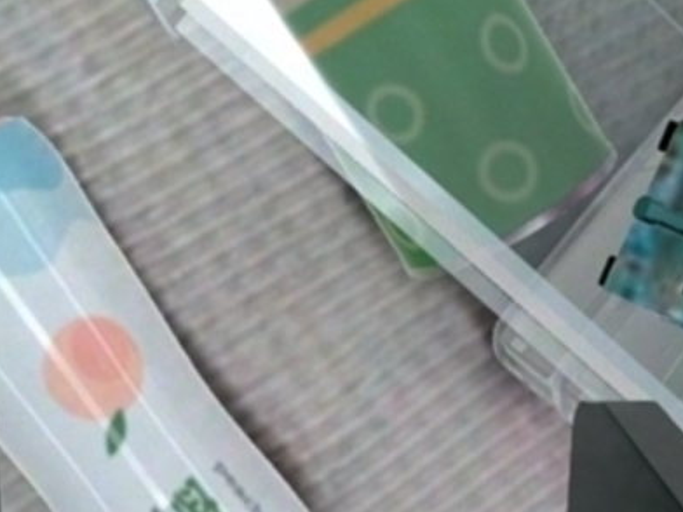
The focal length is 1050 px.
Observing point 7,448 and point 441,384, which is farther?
point 441,384

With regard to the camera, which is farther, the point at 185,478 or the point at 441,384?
the point at 441,384

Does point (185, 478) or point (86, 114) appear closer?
point (185, 478)

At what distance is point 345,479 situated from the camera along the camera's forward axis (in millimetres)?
342

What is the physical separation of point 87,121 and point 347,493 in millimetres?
144

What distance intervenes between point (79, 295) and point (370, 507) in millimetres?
128

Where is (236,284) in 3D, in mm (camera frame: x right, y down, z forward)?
(-33, 9, 328)

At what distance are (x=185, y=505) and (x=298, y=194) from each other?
4.02 inches

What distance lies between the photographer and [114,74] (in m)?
0.315

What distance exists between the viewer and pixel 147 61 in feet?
1.035

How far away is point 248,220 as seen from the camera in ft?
1.070

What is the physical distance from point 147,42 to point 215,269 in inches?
2.85

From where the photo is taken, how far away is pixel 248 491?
0.288 meters

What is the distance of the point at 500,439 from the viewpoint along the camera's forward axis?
1.136 feet

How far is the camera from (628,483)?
0.290ft

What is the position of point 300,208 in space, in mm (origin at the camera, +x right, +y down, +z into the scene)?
(-13, -15, 328)

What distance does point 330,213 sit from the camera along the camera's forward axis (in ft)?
1.079

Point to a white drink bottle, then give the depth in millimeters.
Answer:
(14,323), 263 millimeters
